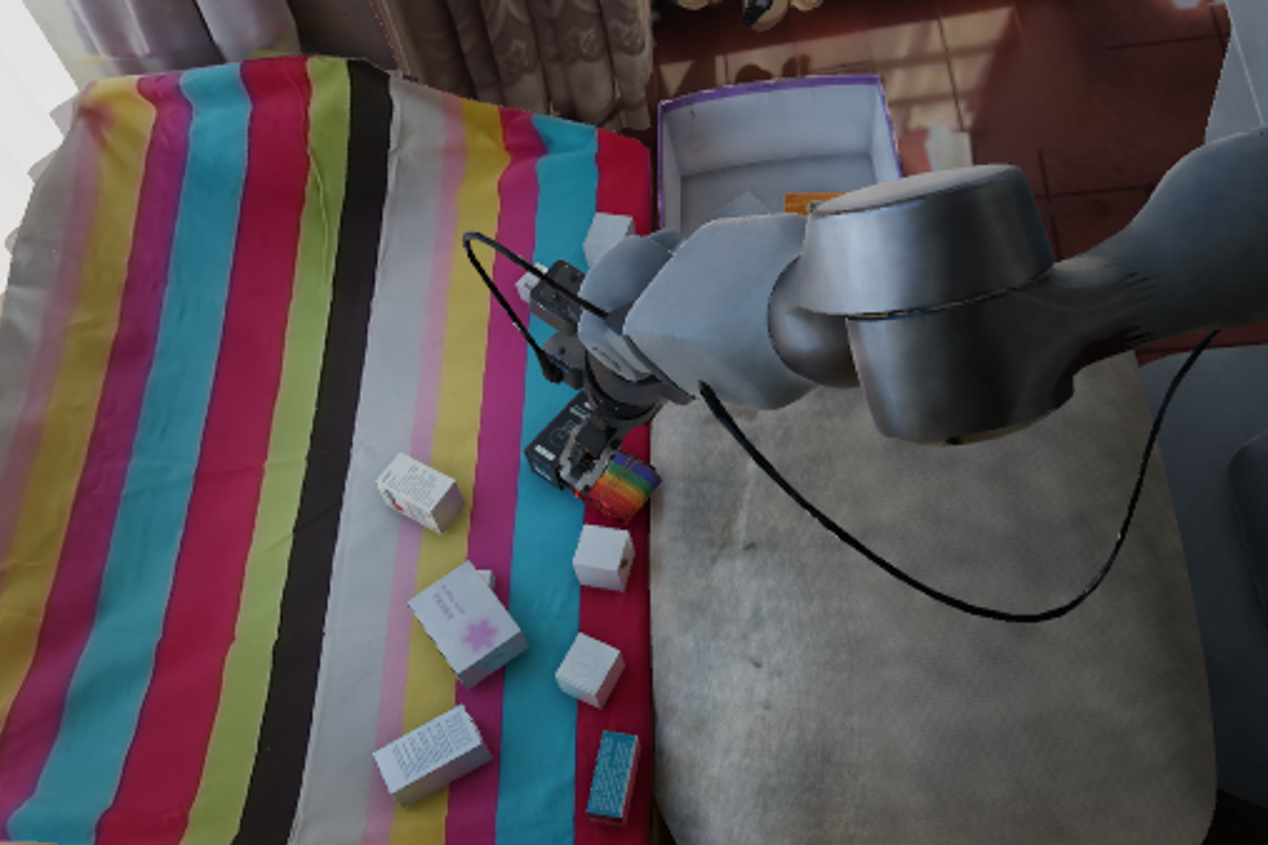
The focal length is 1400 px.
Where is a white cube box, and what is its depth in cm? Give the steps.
Pixel: (611, 556)
Edge pixels: (598, 587), (608, 527)
Size in pixels = √((608 - 598)² + (587 - 527)²) = 61 px
Actual size ≈ 5.5 cm
Depth = focal length × actual size / size in pixels = 1400 × 5.5 / 61 = 126.2 cm
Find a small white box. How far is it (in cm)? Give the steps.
Pixel: (581, 666)
Edge pixels: (576, 696), (603, 642)
Size in pixels = √((603 - 576)² + (696 - 642)²) = 60 px
Actual size ≈ 5.1 cm
Depth = focal length × actual size / size in pixels = 1400 × 5.1 / 60 = 119.0 cm
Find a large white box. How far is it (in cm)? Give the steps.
Pixel: (476, 653)
Edge pixels: (437, 580), (498, 667)
Size in pixels = √((498 - 437)² + (667 - 580)²) = 106 px
Actual size ≈ 9.4 cm
Depth = focal length × actual size / size in pixels = 1400 × 9.4 / 106 = 124.2 cm
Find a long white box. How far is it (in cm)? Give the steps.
Pixel: (436, 748)
Edge pixels: (385, 781), (477, 731)
Size in pixels = √((477 - 385)² + (781 - 731)²) = 105 px
Actual size ≈ 8.5 cm
Depth = focal length × actual size / size in pixels = 1400 × 8.5 / 105 = 113.3 cm
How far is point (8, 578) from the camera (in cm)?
127.2
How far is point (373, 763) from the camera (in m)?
1.204
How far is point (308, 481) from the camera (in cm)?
138.2
